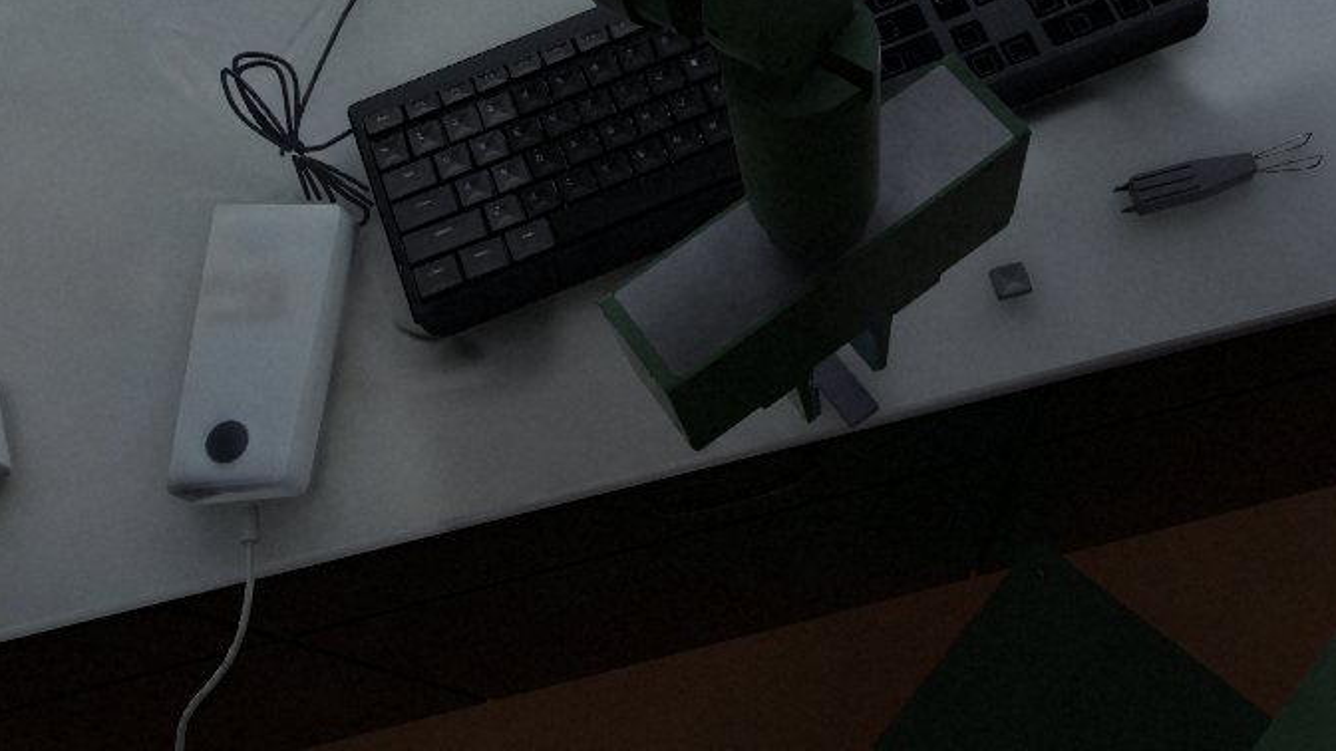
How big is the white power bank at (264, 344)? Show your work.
Actual span: about 15.0 cm
Endpoints: (237, 500), (289, 204)
Apparent span = sqrt((289 - 237)^2 + (500 - 204)^2) = 301 px
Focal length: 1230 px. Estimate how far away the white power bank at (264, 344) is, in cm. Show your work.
Distance = focal length * actual span / apparent span = 1230 * 15.0 / 301 = 61.3 cm
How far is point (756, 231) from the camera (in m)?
0.42
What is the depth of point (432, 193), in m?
0.62
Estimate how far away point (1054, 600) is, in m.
1.01
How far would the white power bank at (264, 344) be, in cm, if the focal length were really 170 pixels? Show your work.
Distance = focal length * actual span / apparent span = 170 * 15.0 / 301 = 8.5 cm
